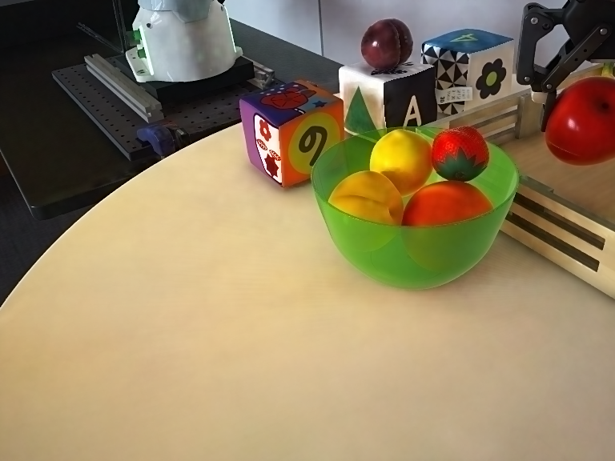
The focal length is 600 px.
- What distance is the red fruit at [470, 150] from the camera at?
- The depth is 451 mm.
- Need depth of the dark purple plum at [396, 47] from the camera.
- Depth: 619 mm.
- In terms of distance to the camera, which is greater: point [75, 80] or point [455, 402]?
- Point [75, 80] is the more distant one.
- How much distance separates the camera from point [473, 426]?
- It's about 360 mm away.
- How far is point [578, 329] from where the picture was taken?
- Close to 419 mm.
